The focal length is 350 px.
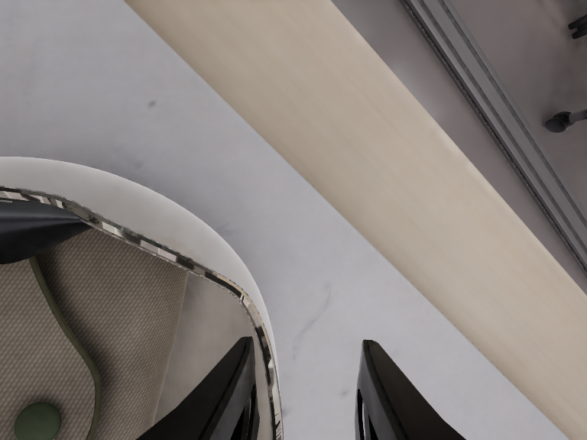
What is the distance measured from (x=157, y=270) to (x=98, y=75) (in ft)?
0.294

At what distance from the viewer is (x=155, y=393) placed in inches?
4.77

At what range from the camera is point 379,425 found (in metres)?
0.067

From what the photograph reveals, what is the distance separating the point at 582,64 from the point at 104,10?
1.154 meters

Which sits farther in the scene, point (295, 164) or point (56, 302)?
point (295, 164)

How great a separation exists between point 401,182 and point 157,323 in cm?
14.2

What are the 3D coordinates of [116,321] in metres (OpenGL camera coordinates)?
(-0.056, -0.032, -0.111)

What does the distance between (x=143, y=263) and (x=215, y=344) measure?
5.7cm

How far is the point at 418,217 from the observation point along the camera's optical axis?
199mm

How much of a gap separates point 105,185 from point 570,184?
115.9 cm

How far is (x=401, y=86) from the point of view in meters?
0.188

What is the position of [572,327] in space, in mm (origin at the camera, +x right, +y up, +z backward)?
(181, -70, -227)

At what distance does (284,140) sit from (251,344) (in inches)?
4.52

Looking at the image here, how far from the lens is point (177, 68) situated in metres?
0.150

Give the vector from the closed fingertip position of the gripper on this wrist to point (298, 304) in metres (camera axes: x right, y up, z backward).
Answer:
(-0.001, -0.003, -0.076)

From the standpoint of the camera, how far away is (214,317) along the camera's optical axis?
0.498 ft

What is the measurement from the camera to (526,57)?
86.7 cm

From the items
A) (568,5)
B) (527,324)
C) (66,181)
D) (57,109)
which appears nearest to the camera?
(66,181)

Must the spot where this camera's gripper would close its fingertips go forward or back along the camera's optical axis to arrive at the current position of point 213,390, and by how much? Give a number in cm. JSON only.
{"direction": "back", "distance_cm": 2.8}

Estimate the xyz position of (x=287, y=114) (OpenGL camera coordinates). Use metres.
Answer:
(-0.003, 0.054, -0.179)

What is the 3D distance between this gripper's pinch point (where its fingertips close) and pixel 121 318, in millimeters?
60

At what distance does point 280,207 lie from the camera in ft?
0.542

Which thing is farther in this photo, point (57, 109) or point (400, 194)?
point (400, 194)

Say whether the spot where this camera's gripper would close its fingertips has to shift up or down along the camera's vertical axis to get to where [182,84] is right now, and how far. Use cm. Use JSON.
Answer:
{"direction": "up", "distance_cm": 9.7}

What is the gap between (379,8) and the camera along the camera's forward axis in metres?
0.791

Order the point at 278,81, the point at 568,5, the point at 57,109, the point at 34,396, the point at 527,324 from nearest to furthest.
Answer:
the point at 34,396 → the point at 57,109 → the point at 278,81 → the point at 527,324 → the point at 568,5

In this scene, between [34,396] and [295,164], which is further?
[295,164]
